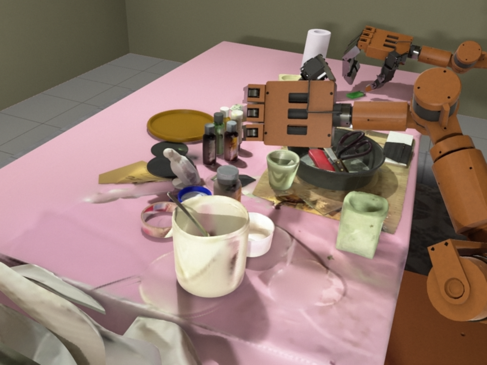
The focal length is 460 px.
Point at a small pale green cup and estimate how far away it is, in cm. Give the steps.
Position in the image: (277, 157)
Endpoints: (273, 188), (286, 150)
Size in pixels = √((286 − 273)² + (188 − 150)²) = 40 px
Real size ≈ 9.3 cm
Depth = focal length × real size / size in pixels = 460 × 9.3 / 40 = 107.0 cm
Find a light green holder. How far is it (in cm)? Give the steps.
Position in the image: (354, 218)
Endpoints: (352, 252), (369, 193)
Size in pixels = √((369 − 352)² + (252 − 193)²) = 61 px
Real size ≈ 11.8 cm
Depth = focal length × real size / size in pixels = 460 × 11.8 / 61 = 89.0 cm
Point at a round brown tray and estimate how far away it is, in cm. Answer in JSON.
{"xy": [192, 131], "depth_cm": 127.9}
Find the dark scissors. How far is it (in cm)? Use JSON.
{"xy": [341, 149], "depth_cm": 114.8}
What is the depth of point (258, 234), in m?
0.908
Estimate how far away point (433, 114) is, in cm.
70.0
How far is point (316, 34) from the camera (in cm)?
139.6
